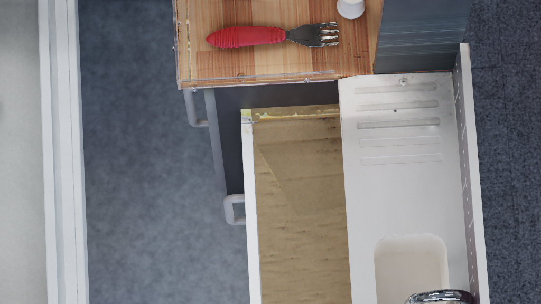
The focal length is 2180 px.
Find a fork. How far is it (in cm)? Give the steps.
Location: (234, 36)
Edges: (206, 39), (320, 34)
Size in pixels = √((320 - 206)² + (39 - 34)²) = 114 px
Physical size ≈ 12.1 cm
Distance from the camera = focal length · physical size / size in pixels = 2180 · 12.1 / 114 = 231.4 cm
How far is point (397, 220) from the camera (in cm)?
225.6
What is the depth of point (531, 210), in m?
2.833
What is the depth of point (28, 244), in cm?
229.8
